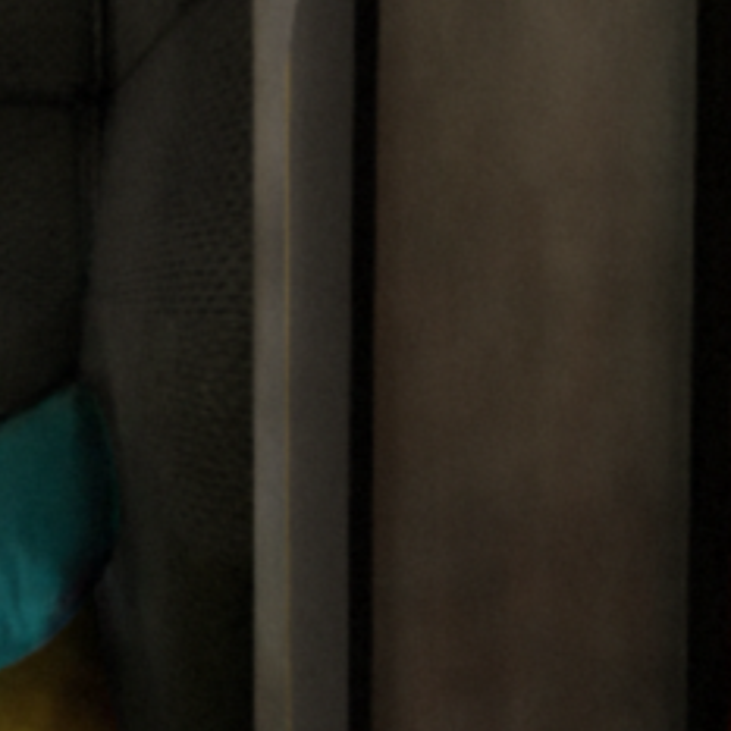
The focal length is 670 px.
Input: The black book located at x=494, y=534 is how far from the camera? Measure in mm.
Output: Roughly 87mm
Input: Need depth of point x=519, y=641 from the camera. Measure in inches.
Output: Roughly 3.5in
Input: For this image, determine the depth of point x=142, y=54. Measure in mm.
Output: Roughly 756mm
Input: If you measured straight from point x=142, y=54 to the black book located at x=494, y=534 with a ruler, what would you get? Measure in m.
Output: Roughly 0.839m
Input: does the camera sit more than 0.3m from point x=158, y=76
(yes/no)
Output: Yes
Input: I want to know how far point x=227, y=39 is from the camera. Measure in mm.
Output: Roughly 504mm
